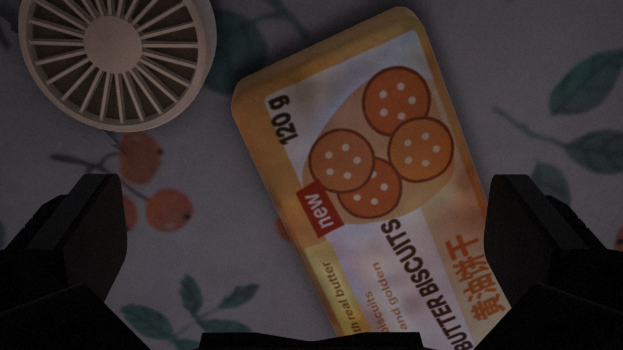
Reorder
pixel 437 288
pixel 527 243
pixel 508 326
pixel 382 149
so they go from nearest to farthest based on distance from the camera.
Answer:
pixel 508 326 → pixel 527 243 → pixel 382 149 → pixel 437 288

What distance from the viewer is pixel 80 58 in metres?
0.212

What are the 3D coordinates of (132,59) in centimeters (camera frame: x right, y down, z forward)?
(-5.9, -3.8, 20.8)

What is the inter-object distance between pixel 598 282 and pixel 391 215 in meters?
0.144

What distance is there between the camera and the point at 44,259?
11.0cm

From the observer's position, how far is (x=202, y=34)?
0.677 feet

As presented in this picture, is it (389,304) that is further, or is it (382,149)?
(389,304)

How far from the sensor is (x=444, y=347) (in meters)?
0.274

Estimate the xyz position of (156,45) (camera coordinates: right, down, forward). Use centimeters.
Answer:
(-5.1, -4.2, 20.8)

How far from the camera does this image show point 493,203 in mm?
145

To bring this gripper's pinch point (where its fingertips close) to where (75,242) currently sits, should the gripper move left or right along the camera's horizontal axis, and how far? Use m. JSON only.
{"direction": "left", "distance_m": 0.042}

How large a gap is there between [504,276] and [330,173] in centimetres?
10.8

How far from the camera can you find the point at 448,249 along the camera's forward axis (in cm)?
25.2

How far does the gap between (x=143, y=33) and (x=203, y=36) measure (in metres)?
0.020

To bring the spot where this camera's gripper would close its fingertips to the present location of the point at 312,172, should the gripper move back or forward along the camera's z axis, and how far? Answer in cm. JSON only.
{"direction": "forward", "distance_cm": 8.3}

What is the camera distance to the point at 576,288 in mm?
98

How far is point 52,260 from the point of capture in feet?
0.363

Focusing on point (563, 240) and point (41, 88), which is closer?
point (563, 240)

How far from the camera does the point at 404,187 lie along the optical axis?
0.785 feet

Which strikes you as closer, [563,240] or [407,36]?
[563,240]

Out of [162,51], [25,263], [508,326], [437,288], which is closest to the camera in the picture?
[508,326]

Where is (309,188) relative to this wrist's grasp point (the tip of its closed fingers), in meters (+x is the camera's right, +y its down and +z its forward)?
(0.000, -0.001, 0.085)

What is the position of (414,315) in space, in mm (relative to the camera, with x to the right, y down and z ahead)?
(43, 58, 265)

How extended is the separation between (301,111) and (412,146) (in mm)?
43

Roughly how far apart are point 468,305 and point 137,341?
0.682ft

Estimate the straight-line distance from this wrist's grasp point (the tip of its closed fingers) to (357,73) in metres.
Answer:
0.082

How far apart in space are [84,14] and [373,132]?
10.6cm
